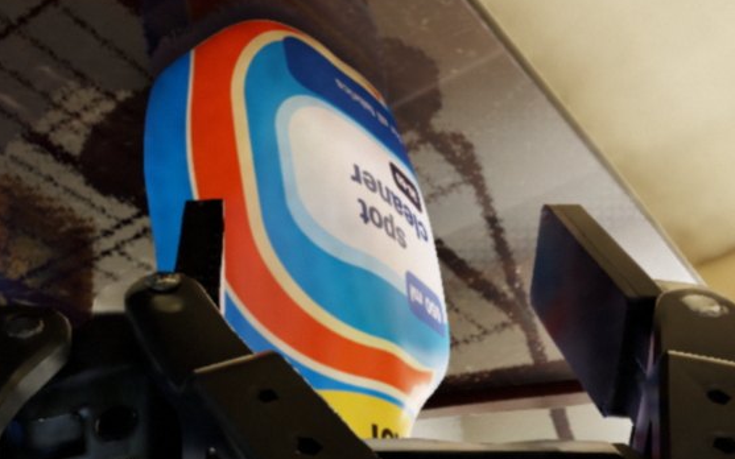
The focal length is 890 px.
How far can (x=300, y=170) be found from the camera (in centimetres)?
28.4

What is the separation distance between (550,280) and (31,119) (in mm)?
262

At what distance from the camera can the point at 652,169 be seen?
682 mm

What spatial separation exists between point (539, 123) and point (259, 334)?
0.205 m

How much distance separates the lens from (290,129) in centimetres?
29.1

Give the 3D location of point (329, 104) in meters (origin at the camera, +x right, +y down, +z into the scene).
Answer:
(-0.014, -0.045, 0.314)

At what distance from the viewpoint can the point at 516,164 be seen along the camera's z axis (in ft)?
1.451

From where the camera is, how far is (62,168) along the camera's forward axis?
15.15 inches

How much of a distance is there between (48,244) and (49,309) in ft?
1.107

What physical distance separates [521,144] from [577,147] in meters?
0.029

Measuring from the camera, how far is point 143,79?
1.144 ft

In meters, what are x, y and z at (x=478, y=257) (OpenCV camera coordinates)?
(0.060, 0.015, 0.511)

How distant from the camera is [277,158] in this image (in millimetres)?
283

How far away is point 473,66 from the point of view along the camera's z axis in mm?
378

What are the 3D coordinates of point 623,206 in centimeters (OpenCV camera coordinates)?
(13.3, -1.4, 49.1)

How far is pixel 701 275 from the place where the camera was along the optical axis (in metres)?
0.810
